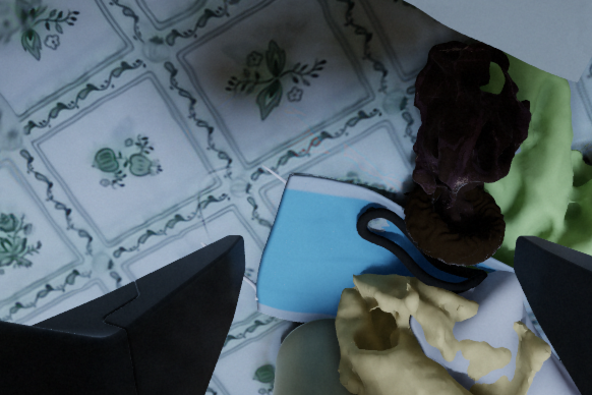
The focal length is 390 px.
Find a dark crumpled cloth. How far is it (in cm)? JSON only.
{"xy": [455, 119], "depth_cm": 18.2}
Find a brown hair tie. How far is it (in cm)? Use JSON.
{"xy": [490, 239], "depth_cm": 20.0}
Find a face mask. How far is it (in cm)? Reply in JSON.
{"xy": [510, 307], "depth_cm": 20.0}
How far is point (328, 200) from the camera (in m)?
0.229
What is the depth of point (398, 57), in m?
0.210
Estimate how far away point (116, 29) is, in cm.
20.9
